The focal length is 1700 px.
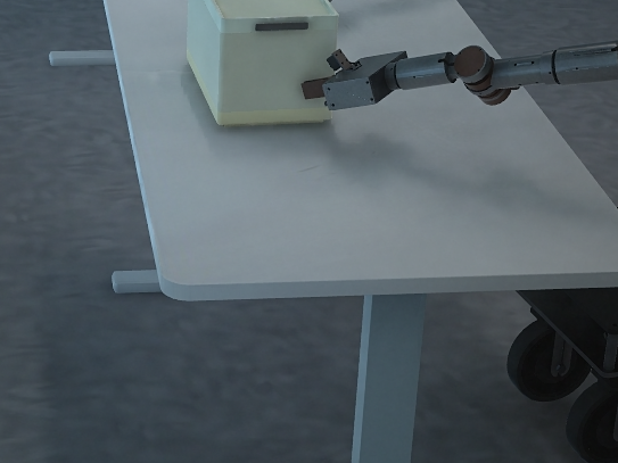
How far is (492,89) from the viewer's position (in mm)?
2599

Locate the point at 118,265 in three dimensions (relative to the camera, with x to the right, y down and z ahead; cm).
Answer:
(-45.2, 8.1, 404.7)

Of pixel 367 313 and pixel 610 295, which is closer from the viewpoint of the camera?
pixel 367 313

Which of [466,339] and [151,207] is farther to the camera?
[466,339]

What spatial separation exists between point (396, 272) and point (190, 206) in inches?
13.47

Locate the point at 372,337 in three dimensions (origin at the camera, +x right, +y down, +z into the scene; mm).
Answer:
(92, 153, 2465)

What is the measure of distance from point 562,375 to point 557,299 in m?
0.240

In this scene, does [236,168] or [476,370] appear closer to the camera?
[236,168]

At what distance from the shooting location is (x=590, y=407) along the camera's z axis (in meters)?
3.257

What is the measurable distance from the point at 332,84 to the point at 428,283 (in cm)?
44.4

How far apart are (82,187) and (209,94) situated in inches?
66.97

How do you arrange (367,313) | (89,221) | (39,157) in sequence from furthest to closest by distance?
(39,157) → (89,221) → (367,313)

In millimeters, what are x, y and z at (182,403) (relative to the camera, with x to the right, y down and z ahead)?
(-260, 354, 3508)

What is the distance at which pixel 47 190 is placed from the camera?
14.452ft

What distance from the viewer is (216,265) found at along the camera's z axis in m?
2.313

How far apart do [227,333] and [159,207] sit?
1338mm

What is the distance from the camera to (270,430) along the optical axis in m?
3.433

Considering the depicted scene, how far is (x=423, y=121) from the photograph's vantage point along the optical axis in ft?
9.266

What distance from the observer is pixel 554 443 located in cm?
345.1

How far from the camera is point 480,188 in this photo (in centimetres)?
259.2

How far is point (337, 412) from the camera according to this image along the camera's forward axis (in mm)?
3510

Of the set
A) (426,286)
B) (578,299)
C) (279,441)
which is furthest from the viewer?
(279,441)

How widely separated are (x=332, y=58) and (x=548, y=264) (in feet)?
1.739
